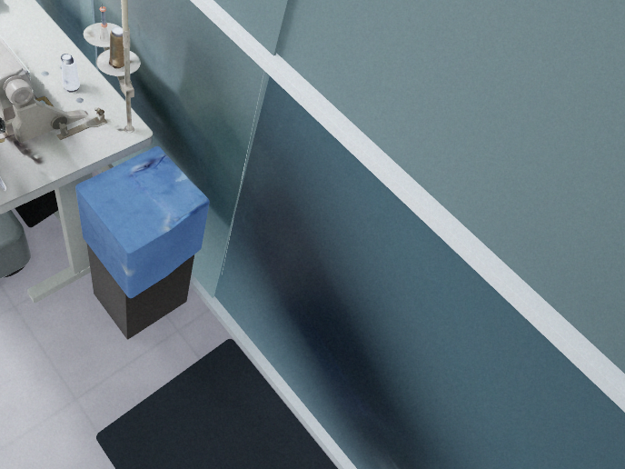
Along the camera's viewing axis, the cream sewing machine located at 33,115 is 5.2 feet out.
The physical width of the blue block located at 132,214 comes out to 1.3 feet.
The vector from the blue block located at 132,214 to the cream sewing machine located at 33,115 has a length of 1.3 feet.
